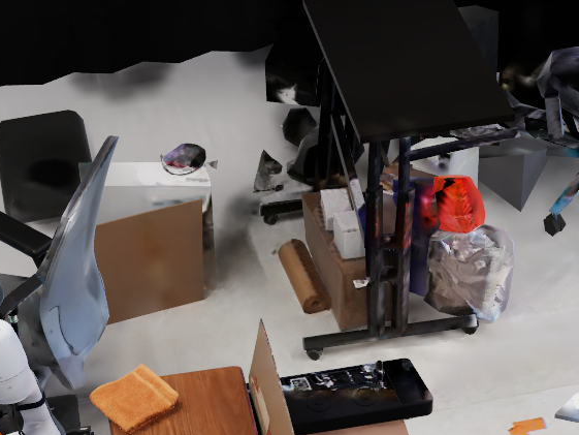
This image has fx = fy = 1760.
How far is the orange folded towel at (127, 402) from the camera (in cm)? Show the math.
Real span ≈ 17.0 cm
Edges: (106, 416), (164, 381)
Apparent span = sqrt((164 - 106)^2 + (416 - 381)^2) = 68 px
Depth = focal length * real span / apparent span = 1760 * 17.0 / 68 = 440.0 cm
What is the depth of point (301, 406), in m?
4.425
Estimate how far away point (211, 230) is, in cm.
571.0
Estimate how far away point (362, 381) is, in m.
4.475
